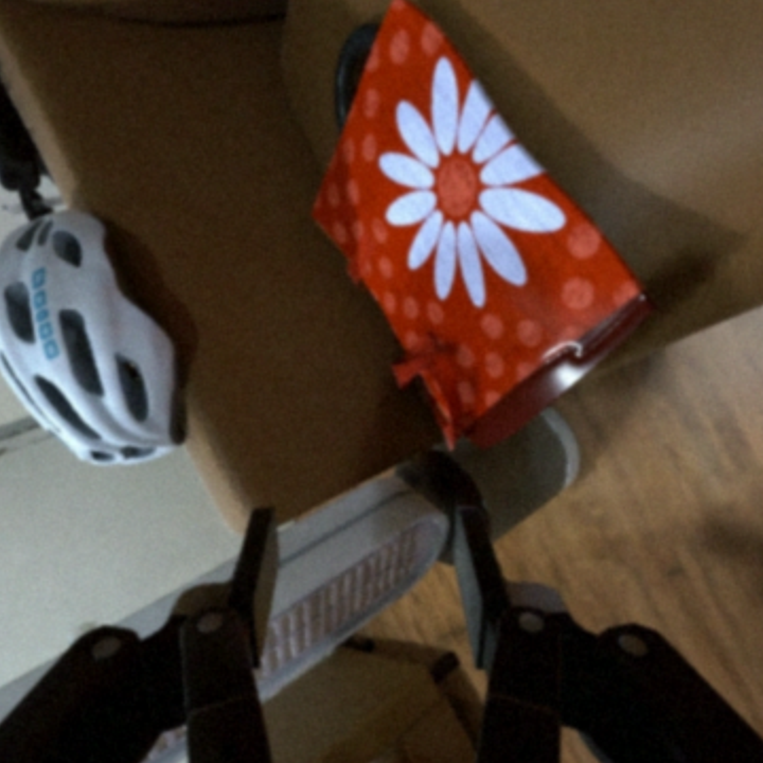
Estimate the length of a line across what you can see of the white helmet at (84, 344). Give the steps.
True span ≈ 13.7 cm
Opposite edges: (12, 388), (144, 309)
Apparent span = √((144 − 12)² + (388 − 309)²) = 154 px
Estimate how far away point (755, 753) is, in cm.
8.1
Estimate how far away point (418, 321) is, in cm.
46.4
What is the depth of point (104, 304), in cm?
42.2
